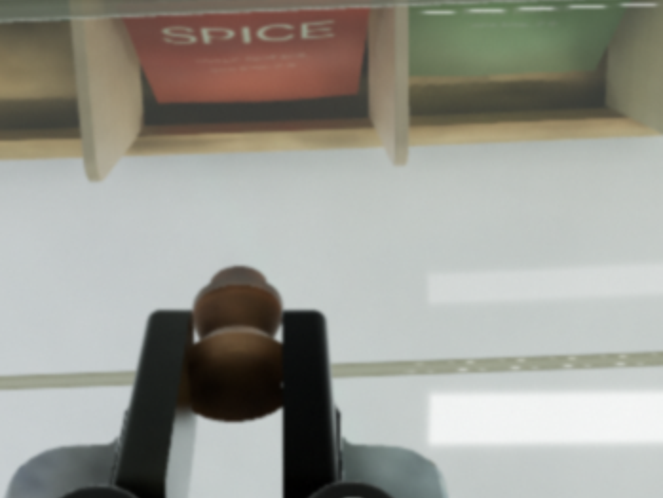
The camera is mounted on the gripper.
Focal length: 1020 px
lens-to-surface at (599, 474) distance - 35.1 cm
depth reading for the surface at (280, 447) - 34.3 cm
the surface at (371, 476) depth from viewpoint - 12.3 cm
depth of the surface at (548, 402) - 34.1 cm
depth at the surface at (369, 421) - 34.1 cm
